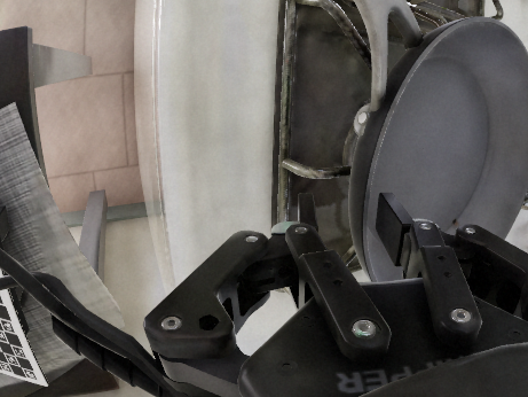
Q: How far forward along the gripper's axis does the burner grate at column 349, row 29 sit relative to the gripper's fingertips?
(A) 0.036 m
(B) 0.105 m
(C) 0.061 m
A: (A) 0.036 m
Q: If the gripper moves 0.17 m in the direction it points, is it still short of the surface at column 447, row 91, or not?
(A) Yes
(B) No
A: (B) No
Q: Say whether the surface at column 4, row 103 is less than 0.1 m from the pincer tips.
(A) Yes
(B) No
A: (B) No
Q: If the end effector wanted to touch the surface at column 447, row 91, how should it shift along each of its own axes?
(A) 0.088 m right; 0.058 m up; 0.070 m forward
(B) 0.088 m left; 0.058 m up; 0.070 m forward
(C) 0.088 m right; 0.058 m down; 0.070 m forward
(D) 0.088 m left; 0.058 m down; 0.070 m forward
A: (A) 0.088 m right; 0.058 m up; 0.070 m forward
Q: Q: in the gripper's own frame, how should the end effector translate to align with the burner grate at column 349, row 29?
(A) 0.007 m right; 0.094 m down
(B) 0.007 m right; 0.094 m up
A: (B) 0.007 m right; 0.094 m up
